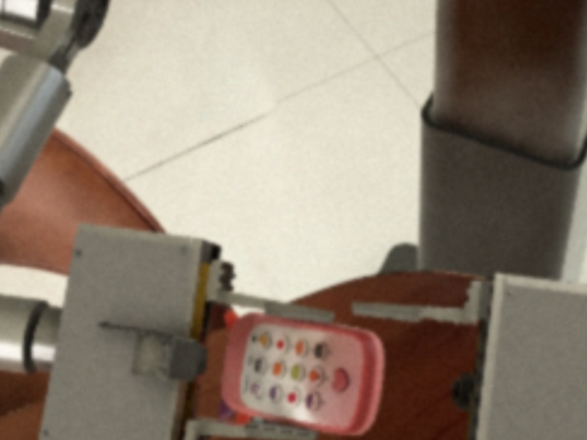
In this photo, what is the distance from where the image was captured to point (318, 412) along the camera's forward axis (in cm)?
75.1

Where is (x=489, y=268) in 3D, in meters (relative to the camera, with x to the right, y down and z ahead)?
(0.205, 0.050, 1.237)

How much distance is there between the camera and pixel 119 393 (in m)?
0.765

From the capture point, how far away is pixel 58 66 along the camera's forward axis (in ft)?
3.162

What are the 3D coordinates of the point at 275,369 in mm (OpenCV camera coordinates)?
(-11, 95, 780)

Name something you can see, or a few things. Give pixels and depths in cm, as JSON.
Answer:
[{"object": "pink toy phone", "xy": [289, 378], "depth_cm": 77.3}]

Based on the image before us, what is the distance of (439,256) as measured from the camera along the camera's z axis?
4.146 feet

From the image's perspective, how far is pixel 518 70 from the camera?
100.2 cm

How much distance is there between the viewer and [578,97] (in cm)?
99.9

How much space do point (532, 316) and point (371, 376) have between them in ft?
0.344

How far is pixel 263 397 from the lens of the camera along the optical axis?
78.7 centimetres

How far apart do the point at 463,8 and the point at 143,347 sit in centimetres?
40.6

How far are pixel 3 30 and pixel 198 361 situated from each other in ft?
1.224

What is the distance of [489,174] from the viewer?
1116 millimetres
